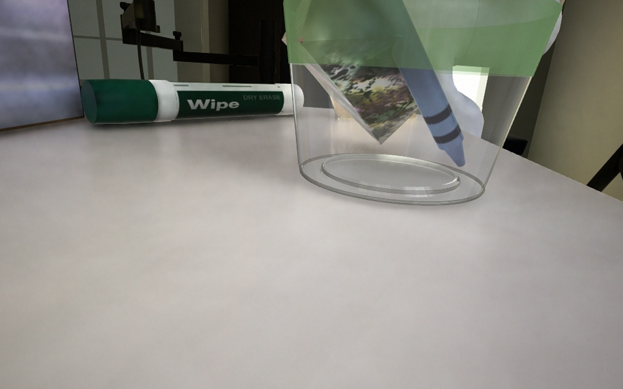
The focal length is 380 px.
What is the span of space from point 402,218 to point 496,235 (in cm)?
1.9

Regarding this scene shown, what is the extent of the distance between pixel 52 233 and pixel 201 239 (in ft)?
0.080

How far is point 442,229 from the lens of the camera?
0.077 metres

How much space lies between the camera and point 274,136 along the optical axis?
6.48 inches

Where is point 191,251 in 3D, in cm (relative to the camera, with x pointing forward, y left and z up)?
(6.1, 1.9, -0.9)

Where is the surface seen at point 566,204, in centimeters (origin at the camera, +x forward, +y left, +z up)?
(9.8, -6.6, -0.3)

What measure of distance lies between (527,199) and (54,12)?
0.182 metres

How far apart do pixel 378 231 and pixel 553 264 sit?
0.030 metres

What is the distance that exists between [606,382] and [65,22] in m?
0.199

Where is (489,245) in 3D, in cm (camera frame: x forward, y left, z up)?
(7.1, -3.3, -1.0)

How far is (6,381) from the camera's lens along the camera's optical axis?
3.5 cm

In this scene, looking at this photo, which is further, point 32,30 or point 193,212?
point 32,30

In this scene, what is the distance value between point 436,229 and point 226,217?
0.042m

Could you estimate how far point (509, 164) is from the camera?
14.0 cm

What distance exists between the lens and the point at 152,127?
0.166 metres

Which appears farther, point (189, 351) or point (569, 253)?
point (569, 253)

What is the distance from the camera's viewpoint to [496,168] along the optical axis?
13.4 cm

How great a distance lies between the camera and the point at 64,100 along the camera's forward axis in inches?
6.37

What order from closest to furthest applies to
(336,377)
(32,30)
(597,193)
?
(336,377), (597,193), (32,30)

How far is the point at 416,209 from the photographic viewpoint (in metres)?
0.088

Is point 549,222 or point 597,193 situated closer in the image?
point 549,222

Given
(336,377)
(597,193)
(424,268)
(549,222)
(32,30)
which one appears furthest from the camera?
(32,30)

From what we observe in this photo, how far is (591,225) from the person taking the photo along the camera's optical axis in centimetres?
8.5
